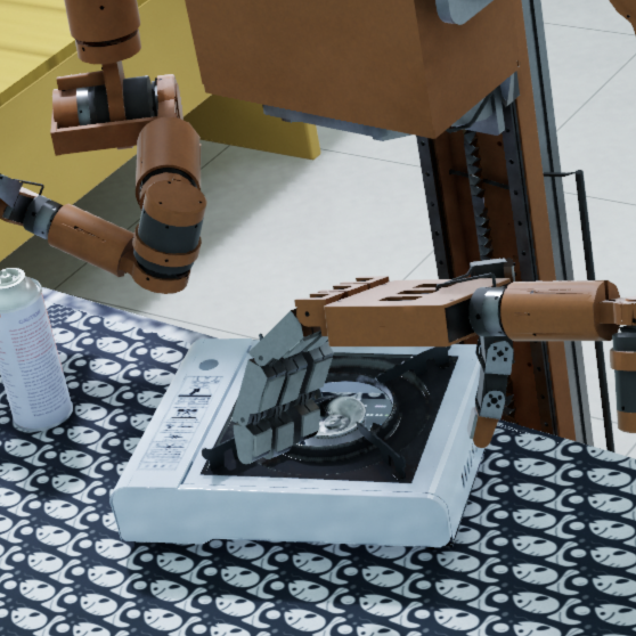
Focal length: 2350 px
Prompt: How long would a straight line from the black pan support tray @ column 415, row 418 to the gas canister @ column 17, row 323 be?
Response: around 0.44 meters

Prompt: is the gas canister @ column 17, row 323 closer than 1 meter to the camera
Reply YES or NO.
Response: NO

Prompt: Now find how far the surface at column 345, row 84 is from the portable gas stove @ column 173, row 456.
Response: around 0.41 meters

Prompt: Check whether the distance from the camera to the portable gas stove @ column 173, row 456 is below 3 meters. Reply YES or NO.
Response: YES

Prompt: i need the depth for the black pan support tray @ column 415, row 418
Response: around 2.30 meters

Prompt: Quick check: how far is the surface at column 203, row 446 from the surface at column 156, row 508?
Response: around 0.08 meters

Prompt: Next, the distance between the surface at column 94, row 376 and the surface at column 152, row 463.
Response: around 0.32 meters

